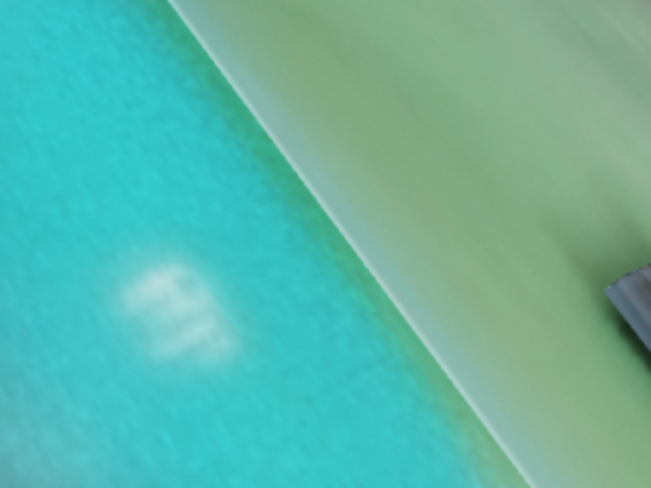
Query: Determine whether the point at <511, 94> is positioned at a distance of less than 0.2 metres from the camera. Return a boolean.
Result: false
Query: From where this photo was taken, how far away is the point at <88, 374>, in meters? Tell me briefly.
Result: Its depth is about 0.200 metres.
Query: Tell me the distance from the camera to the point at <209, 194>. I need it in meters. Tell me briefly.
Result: I'd say 0.232 metres.
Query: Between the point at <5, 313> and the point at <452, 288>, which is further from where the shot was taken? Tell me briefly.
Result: That's the point at <452, 288>.
